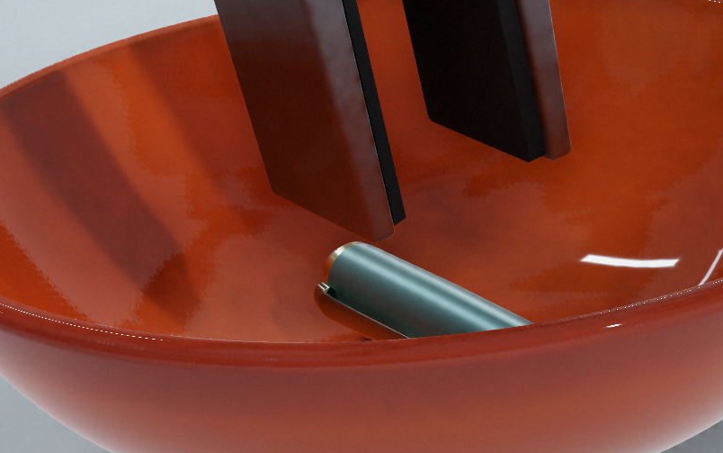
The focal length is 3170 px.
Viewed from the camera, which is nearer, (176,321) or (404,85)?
(176,321)

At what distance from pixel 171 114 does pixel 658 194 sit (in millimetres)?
81

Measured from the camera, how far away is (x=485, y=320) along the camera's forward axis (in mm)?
463

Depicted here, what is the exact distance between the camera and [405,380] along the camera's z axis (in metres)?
0.40

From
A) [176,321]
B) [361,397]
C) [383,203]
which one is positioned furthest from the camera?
[176,321]

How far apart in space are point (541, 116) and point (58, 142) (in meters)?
0.09

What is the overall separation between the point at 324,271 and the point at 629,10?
7.1 centimetres

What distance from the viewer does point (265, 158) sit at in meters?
0.47

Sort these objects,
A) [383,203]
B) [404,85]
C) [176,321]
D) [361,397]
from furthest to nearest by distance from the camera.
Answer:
[404,85]
[176,321]
[383,203]
[361,397]

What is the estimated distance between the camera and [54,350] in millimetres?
410

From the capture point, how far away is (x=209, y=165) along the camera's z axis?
0.52m

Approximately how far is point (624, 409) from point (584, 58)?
127mm

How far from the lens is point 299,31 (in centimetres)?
44.3

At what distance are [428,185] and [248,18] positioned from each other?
7.8cm

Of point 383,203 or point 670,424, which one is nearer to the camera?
point 670,424

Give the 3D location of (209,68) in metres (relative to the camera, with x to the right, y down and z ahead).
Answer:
(-0.025, -0.026, 0.525)

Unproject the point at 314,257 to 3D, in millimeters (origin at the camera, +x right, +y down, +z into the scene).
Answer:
(-8, 5, 515)

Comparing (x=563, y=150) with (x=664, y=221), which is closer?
(x=563, y=150)

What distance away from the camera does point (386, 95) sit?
531mm

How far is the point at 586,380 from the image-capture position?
0.40m

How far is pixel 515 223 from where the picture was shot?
517 mm

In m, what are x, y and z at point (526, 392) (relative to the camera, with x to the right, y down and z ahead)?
(0.021, 0.021, 0.400)

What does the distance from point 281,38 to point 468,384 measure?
0.243ft
